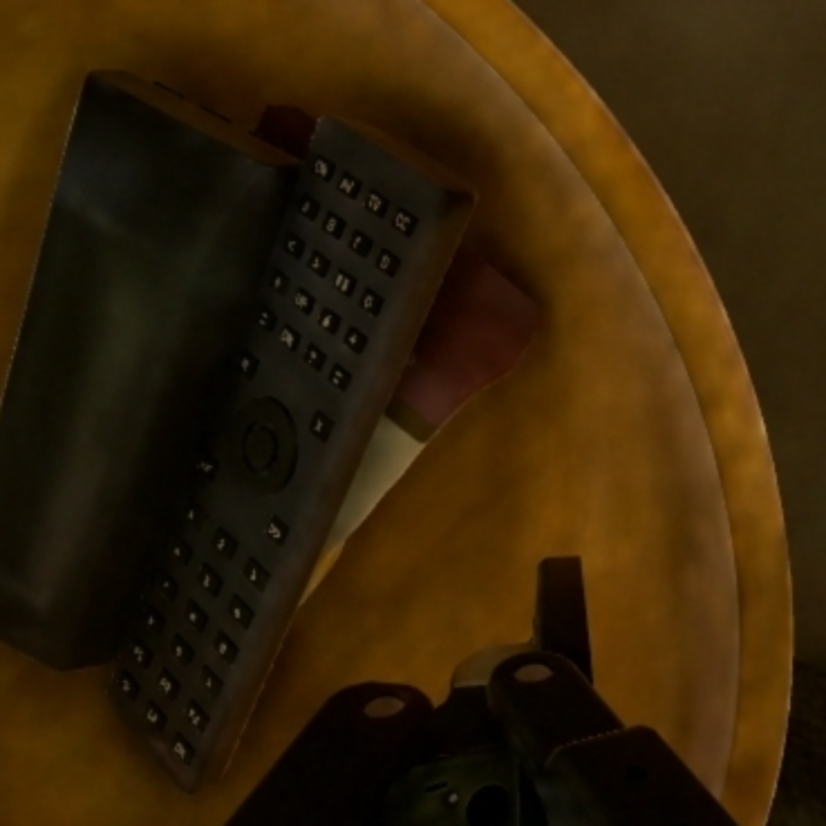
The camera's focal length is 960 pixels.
Question: In the real world, how wide is the black rectangular box near (173, 189)?
Answer: about 49 millimeters

Question: Tell me the distance between the camera and the black rectangular box near (173, 189).
Answer: about 216 millimeters

Question: Roughly how far is the black rectangular box near (173, 189) from the remote near (242, 585) in the actual scene?
Answer: about 101 millimeters

